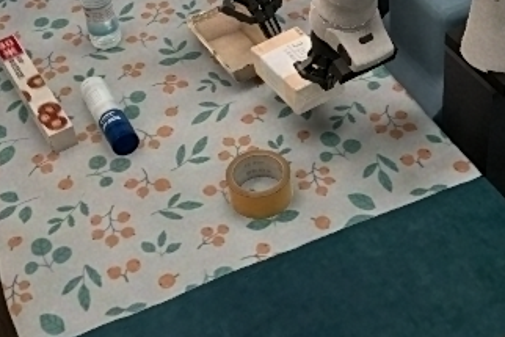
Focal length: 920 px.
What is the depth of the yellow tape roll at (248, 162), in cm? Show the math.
Real size ~ 10.7 cm
Opposite edges: (253, 150), (265, 217)
Size in pixels = sqrt((265 - 253)**2 + (217 - 150)**2) = 68 px
Distance from the camera = focal length * real size / size in pixels = 920 * 10.7 / 68 = 144.8 cm
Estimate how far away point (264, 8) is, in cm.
151.3
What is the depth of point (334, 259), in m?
1.314
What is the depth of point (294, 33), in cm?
151.7
